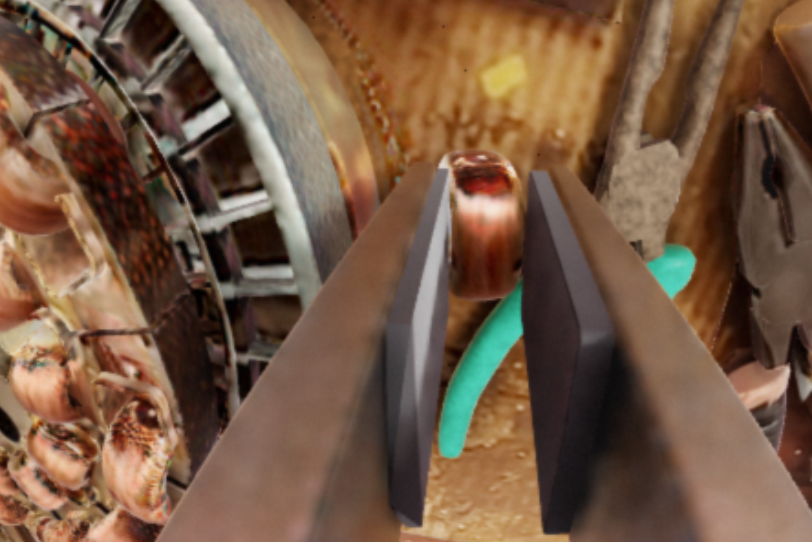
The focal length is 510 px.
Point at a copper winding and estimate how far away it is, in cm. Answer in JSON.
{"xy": [474, 193], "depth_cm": 8.7}
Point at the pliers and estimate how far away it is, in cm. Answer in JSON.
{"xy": [785, 292], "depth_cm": 11.9}
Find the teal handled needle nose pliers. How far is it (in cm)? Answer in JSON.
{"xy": [650, 180], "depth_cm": 11.1}
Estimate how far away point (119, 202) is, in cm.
6.5
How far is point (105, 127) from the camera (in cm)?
6.7
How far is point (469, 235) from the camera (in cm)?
8.7
